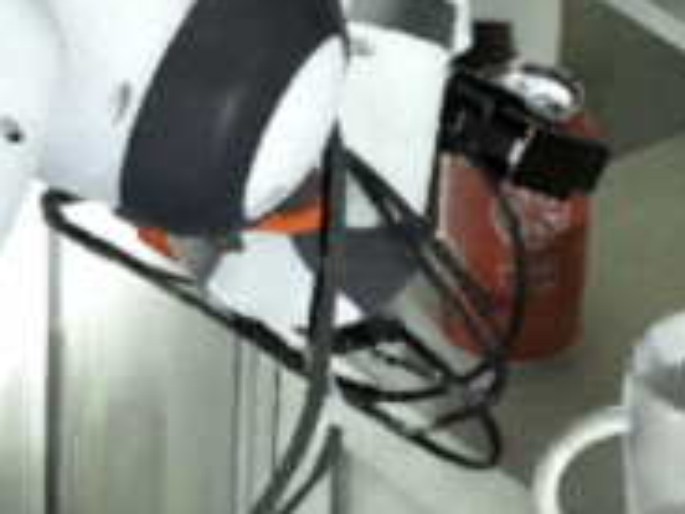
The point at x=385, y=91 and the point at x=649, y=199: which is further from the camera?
the point at x=649, y=199
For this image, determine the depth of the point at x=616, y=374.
roughly 305 centimeters
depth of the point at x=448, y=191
roughly 302 centimeters
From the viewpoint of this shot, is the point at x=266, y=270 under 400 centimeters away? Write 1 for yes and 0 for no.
1
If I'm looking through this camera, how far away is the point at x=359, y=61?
roughly 271 centimeters
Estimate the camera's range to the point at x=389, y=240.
roughly 271 centimeters
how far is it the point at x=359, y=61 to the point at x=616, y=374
roughly 38 centimeters
